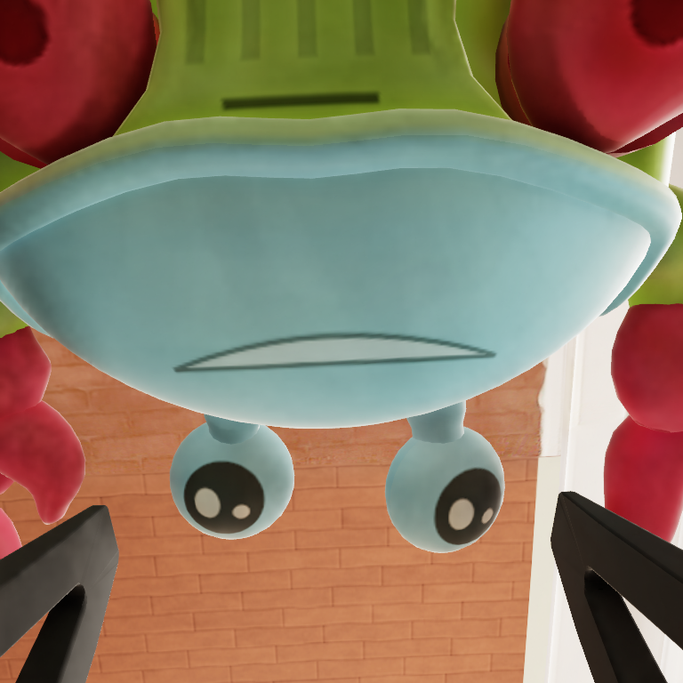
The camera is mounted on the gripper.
Query: Could you tell me how far to the left or right pixel x=24, y=347 is from the fingers, in cm?
Result: Looks like 6.1 centimetres to the left.
Query: What distance is pixel x=673, y=246 from the robot's fingertips, in cm?
Result: Pixel x=673, y=246 is 8.2 centimetres away.
Query: How far above or below the gripper's pointing line does pixel x=24, y=347 sit in the in-hand camera, in cm?
Result: It's 3.4 centimetres up.
Query: How much further along its pointing direction must the tool tip go to reach the level of pixel x=24, y=347, in cm?
Result: 1.2 centimetres.
